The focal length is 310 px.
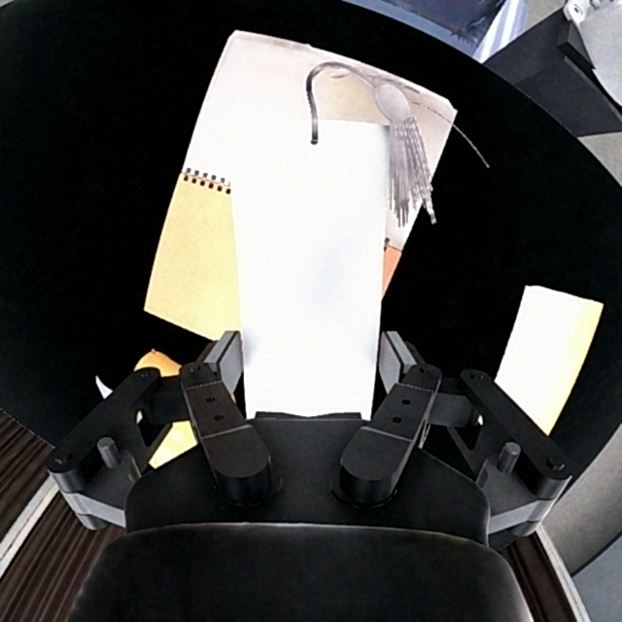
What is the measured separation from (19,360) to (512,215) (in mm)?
673

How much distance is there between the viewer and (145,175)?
0.831 feet

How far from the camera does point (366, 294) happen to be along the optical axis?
0.469 ft

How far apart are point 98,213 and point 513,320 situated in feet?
1.51

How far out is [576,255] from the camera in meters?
0.27

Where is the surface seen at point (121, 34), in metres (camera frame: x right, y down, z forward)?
(-0.201, -0.294, 0.197)

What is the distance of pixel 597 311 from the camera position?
0.928 feet

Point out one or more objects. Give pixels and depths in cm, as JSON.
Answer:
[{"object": "white notebook", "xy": [550, 370], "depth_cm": 31.1}, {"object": "white tasseled bookmark", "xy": [342, 170], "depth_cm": 12.6}]

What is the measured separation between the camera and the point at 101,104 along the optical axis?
0.23 m

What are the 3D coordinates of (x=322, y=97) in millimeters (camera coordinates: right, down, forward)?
(9, -181, 224)

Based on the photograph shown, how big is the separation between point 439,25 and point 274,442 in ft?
1.81

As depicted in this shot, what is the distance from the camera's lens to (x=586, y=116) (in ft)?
0.84

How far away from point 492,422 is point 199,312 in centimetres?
26.3

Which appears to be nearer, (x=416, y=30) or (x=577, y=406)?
(x=416, y=30)

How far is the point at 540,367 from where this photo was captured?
311mm

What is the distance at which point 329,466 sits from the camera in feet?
0.22

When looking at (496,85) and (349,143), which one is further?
(496,85)

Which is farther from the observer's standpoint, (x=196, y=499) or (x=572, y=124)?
(x=572, y=124)
